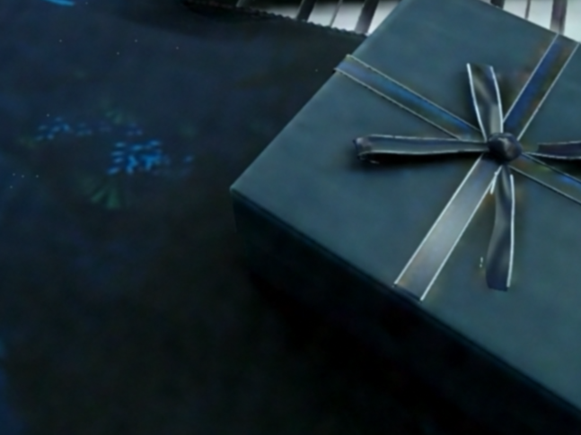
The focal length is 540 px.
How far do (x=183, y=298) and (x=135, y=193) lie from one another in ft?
0.217

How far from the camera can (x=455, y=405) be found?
0.228 meters

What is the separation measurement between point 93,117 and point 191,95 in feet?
0.188

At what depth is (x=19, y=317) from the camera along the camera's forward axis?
0.251 m

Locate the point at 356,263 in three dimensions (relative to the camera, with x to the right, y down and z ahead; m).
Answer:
(0.022, 0.015, 0.185)

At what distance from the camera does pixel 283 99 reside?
1.052ft

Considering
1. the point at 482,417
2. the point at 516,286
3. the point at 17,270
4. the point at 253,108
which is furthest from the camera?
the point at 253,108

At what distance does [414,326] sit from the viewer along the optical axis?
0.624 ft

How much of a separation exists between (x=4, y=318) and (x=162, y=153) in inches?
4.49

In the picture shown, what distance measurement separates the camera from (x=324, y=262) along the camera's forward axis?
196 mm

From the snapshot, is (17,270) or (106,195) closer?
(17,270)

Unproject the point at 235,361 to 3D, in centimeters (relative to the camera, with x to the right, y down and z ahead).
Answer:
(-2.5, 6.5, 24.4)

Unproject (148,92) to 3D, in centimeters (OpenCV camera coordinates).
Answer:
(-8.4, -7.4, 32.1)

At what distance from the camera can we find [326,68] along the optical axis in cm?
33.4

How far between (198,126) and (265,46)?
7.5cm

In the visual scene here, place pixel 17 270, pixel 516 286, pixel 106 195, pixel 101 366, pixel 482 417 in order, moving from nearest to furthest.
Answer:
pixel 516 286, pixel 482 417, pixel 101 366, pixel 17 270, pixel 106 195

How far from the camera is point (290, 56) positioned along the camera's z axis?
1.108 feet

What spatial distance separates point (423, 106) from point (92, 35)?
230 millimetres

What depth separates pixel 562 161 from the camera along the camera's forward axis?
0.682ft

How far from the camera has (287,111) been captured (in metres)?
0.316

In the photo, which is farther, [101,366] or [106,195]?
[106,195]

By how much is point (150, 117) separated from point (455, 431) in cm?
22.6

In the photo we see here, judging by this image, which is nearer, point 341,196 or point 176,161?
point 341,196
